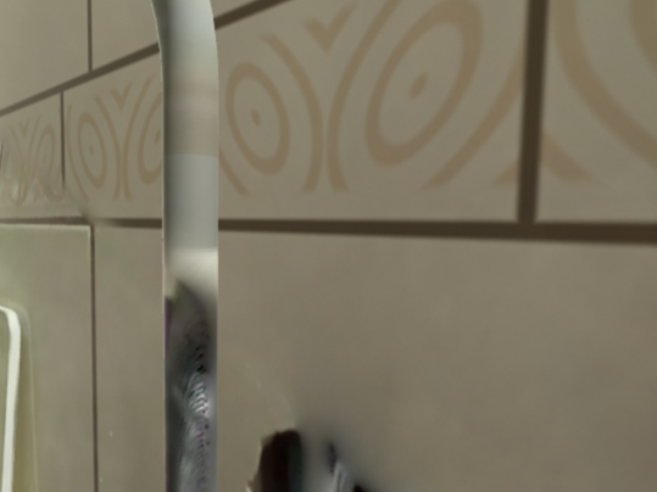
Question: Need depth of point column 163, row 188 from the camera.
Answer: It's about 15.7cm away.

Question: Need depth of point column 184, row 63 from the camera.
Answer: It's about 15.2cm away.

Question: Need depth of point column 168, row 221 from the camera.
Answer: It's about 15.5cm away.

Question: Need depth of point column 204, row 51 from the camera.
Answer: It's about 15.4cm away.

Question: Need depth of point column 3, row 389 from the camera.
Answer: It's about 40.8cm away.

